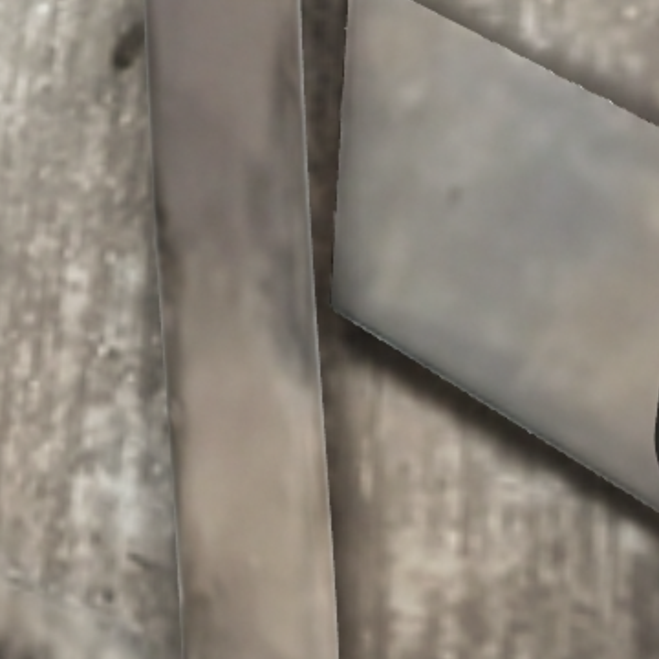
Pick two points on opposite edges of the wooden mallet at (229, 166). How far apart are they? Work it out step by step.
Real size ≈ 3.4 cm
Edge pixels: (152, 170), (307, 163)
Apparent size = sqrt((307 - 152)^2 + (170 - 163)^2) = 155 px
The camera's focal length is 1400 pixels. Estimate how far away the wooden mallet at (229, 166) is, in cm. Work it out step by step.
Depth = focal length * real size / apparent size = 1400 * 3.4 / 155 = 30.7 cm
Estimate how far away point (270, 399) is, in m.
0.30
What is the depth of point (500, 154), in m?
0.31
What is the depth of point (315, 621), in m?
0.30
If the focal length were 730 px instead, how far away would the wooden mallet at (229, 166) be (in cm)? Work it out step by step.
Depth = focal length * real size / apparent size = 730 * 3.4 / 155 = 16.0 cm
